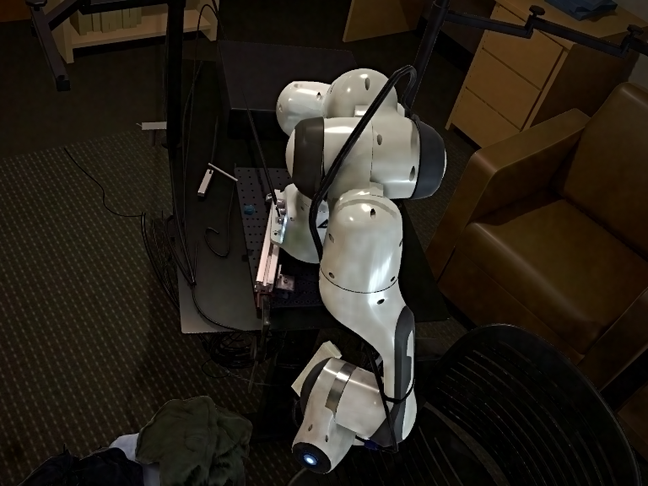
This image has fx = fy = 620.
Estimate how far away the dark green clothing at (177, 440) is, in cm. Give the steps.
Real span ≈ 20.5 cm
Opposite edges: (136, 440), (249, 440)
Span in pixels = 249 − 136 = 113 px
Depth = focal length × real span / span in pixels = 620 × 20.5 / 113 = 112.5 cm
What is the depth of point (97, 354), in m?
1.995
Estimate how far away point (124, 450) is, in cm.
109.8
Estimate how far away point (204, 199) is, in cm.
151.6
